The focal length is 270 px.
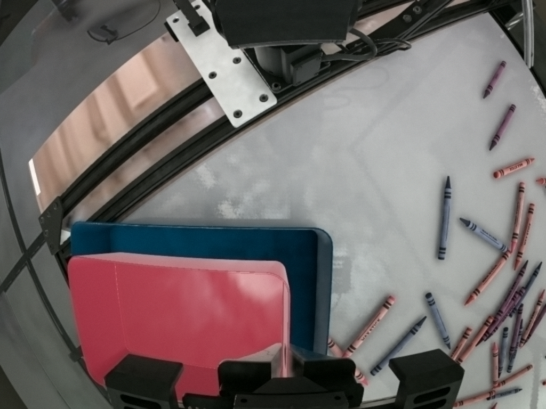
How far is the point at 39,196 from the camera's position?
1.004 ft

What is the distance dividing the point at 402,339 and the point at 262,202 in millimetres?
224

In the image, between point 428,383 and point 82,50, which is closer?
point 428,383

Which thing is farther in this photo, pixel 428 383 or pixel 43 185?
pixel 43 185

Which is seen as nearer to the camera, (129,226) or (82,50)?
(129,226)

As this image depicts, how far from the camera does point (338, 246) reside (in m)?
0.27

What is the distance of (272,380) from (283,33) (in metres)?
0.17

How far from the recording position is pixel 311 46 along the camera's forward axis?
0.18m

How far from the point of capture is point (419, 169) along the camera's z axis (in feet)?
0.85

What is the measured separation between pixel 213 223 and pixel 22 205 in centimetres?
178.8

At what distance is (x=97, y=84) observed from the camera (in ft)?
3.71

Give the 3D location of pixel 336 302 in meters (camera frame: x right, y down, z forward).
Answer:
(0.067, 0.104, 0.265)

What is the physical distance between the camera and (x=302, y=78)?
0.711ft

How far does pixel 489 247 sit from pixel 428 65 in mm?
235

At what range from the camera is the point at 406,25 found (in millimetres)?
219

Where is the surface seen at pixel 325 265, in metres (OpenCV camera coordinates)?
(0.044, 0.052, 0.219)

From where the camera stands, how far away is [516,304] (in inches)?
9.34

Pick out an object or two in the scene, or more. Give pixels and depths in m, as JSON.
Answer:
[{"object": "red crayon", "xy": [513, 168], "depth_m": 0.239}, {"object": "pink crayon", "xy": [361, 338], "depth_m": 0.250}, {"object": "blue crayon", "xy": [406, 339], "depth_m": 0.250}]
